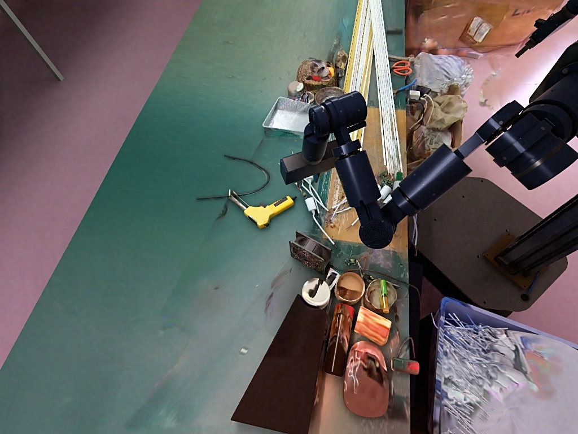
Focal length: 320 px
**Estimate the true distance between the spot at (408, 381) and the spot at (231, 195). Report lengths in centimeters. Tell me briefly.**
About 75.6 centimetres.

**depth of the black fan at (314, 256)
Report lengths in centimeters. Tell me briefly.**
Somewhere near 86.2 centimetres.

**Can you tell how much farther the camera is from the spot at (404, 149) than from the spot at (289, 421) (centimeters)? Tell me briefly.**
The spot at (404, 149) is 44.8 centimetres farther back.

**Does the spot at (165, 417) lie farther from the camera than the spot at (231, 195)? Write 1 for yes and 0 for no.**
0

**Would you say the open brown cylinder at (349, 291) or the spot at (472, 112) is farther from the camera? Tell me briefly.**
That's the spot at (472, 112).

